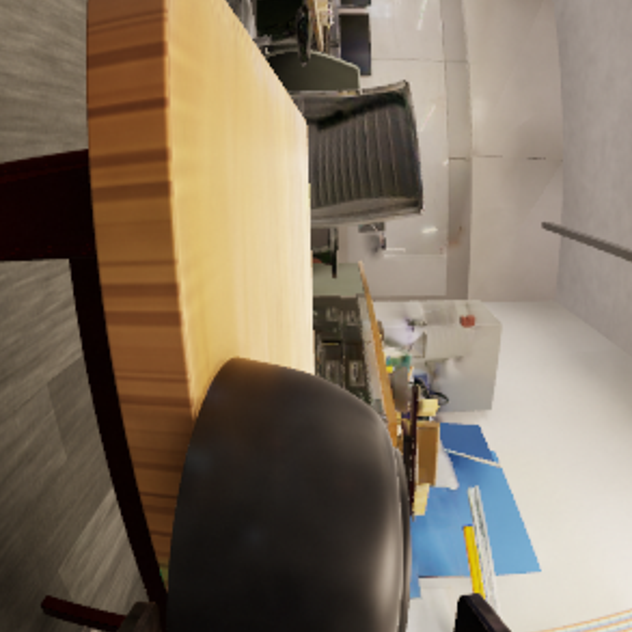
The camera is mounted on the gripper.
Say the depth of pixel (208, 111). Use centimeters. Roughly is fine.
Approx. 15 centimeters
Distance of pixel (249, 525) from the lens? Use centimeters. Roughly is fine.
Approx. 11 centimeters
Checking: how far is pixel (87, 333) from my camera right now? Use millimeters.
Approx. 195 millimeters
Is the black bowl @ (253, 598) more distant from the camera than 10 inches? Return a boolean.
False
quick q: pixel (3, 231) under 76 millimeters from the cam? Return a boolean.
False
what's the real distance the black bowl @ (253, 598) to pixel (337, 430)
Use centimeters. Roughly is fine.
Approx. 6 centimeters
